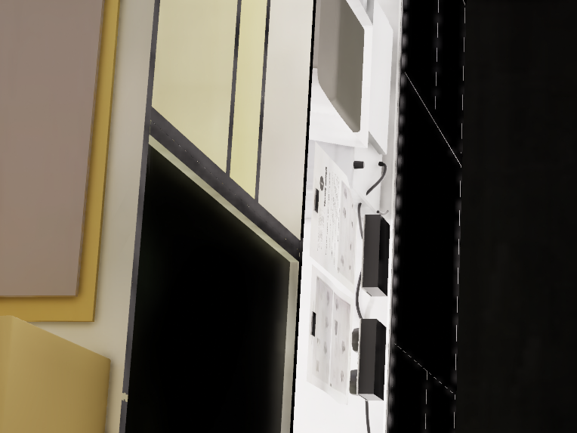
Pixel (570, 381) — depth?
3.91 metres
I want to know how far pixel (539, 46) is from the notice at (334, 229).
1.63 metres
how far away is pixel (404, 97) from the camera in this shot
3.34 metres
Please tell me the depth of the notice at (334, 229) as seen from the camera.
2.74 metres
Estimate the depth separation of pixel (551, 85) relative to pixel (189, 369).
2.08 metres
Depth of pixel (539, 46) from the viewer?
4.17 metres
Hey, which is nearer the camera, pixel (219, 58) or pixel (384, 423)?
pixel (219, 58)
